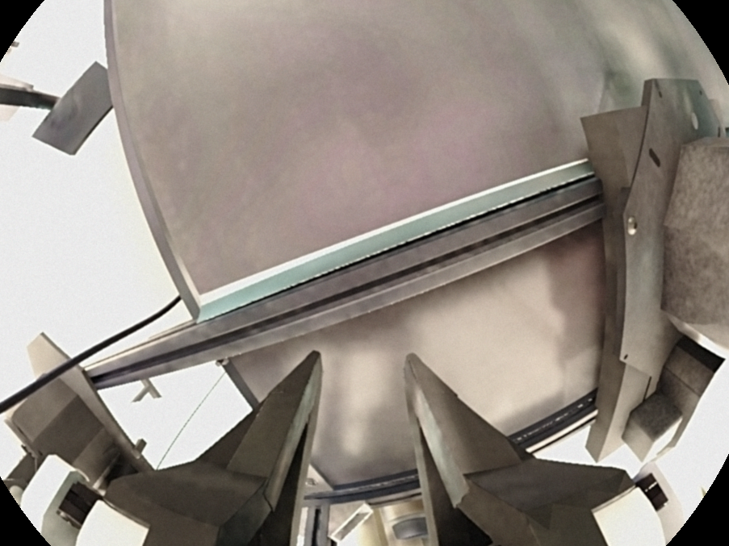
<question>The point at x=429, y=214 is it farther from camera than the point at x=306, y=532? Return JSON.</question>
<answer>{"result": false}</answer>
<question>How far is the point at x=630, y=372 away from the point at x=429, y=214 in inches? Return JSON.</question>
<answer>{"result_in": 6.6}</answer>
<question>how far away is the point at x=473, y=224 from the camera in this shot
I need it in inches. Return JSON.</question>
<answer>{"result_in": 4.4}</answer>
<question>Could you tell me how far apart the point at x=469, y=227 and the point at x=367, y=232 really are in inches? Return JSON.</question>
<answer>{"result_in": 1.8}</answer>
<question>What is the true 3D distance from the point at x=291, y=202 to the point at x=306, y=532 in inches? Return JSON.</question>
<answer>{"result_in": 9.0}</answer>
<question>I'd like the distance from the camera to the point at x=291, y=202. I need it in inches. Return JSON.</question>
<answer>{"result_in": 4.9}</answer>
